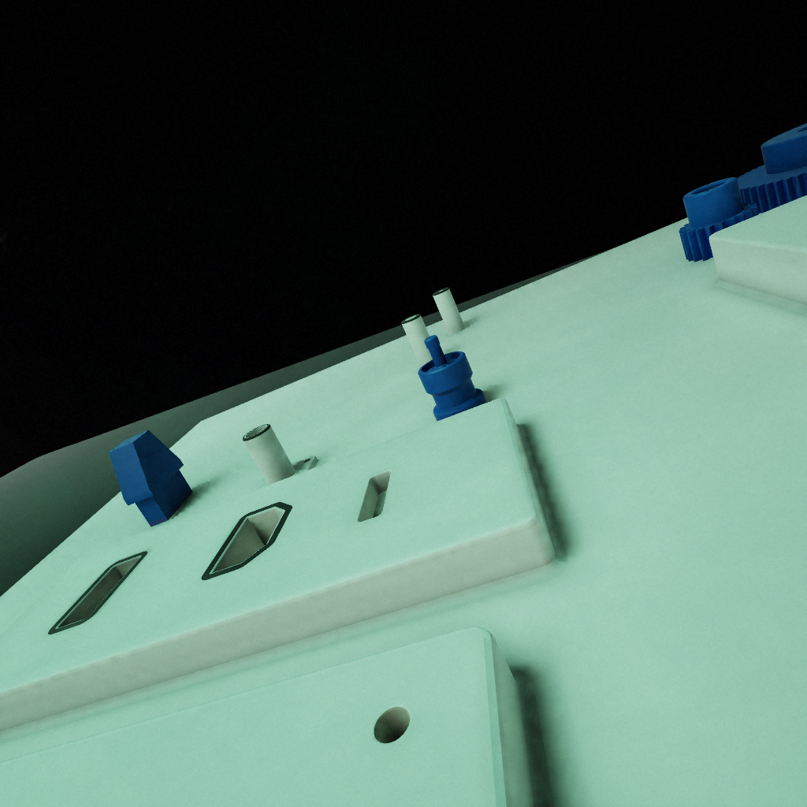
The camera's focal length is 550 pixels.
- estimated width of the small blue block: 27 millimeters
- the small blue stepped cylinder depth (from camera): 139 millimeters
